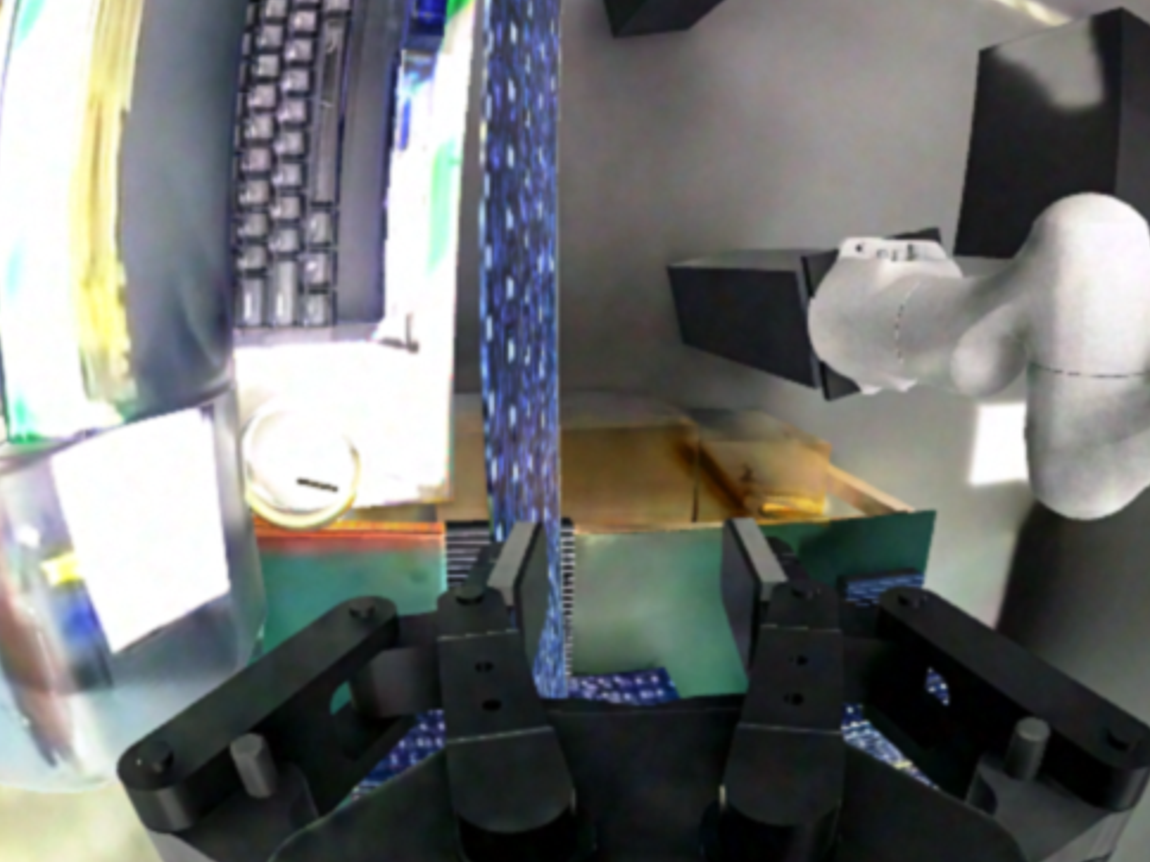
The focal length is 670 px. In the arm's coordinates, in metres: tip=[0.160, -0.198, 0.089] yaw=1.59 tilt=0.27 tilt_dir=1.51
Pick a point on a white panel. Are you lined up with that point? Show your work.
White panel: pixel (169, 518)
Going straight down, the gripper lands at: (547, 435)
Offset right in the picture: about -0.172 m
Offset up in the picture: about -0.030 m
Picture right, in the arm's axes = (cos(yaw), sin(yaw)) = (cos(1.59), sin(1.59)) = (-0.019, 1.000)
Picture up, in the arm's axes = (-sin(yaw), cos(yaw)) = (-1.000, -0.019)
Move = offset right * picture right + offset up * picture up = -0.172 * (-0.019, 1.000) + (-0.030) * (-1.000, -0.019) = (0.033, -0.171) m
New position = tip + move = (0.160, -0.198) + (0.033, -0.171) = (0.193, -0.369) m
Distance to move = sqrt(0.033^2 + (-0.171)^2) = 0.174 m
Lined up (within 0.02 m)? 0.174 >= 0.02, so no
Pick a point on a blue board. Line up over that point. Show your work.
Blue board: pixel (533, 426)
Going straight down, the gripper lands at: (547, 435)
Offset right in the picture: about -0.009 m
Offset up in the picture: about 0.010 m
Picture right, in the arm's axes = (cos(yaw), sin(yaw)) = (cos(1.59), sin(1.59)) = (-0.019, 1.000)
Picture up, in the arm's axes = (-sin(yaw), cos(yaw)) = (-1.000, -0.019)
Move = offset right * picture right + offset up * picture up = -0.009 * (-0.019, 1.000) + 0.010 * (-1.000, -0.019) = (-0.010, -0.009) m
New position = tip + move = (0.160, -0.198) + (-0.010, -0.009) = (0.150, -0.207) m
Distance to move = sqrt((-0.010)^2 + (-0.009)^2) = 0.013 m
Already lined up (within 0.02 m)? 0.013 < 0.02, so yes
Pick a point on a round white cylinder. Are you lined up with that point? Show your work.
Round white cylinder: pixel (288, 521)
Going straight down, the gripper lands at: (547, 435)
Offset right in the picture: about -0.146 m
Offset up in the picture: about -0.077 m
Picture right, in the arm's axes = (cos(yaw), sin(yaw)) = (cos(1.59), sin(1.59)) = (-0.019, 1.000)
Picture up, in the arm's axes = (-sin(yaw), cos(yaw)) = (-1.000, -0.019)
Move = offset right * picture right + offset up * picture up = -0.146 * (-0.019, 1.000) + (-0.077) * (-1.000, -0.019) = (0.080, -0.145) m
New position = tip + move = (0.160, -0.198) + (0.080, -0.145) = (0.240, -0.343) m
Distance to move = sqrt(0.080^2 + (-0.145)^2) = 0.166 m
Lined up (within 0.02 m)? 0.166 >= 0.02, so no
